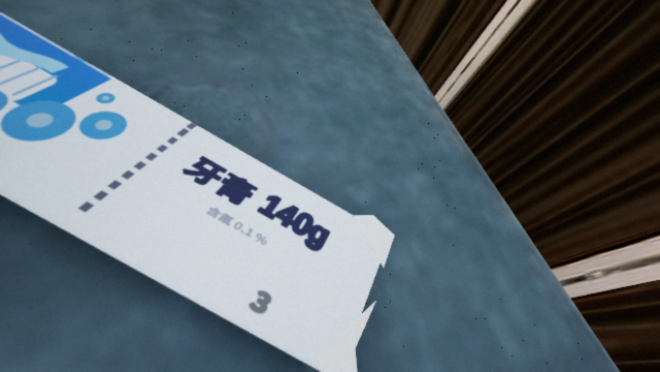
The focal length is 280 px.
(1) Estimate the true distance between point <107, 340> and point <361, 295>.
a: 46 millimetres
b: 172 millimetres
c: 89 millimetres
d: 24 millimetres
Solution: c: 89 millimetres
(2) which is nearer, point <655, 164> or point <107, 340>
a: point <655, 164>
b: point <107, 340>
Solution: b: point <107, 340>
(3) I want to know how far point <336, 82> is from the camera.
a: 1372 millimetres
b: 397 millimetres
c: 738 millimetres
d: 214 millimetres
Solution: d: 214 millimetres
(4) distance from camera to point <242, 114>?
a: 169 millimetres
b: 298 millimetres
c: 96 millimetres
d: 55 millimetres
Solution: a: 169 millimetres
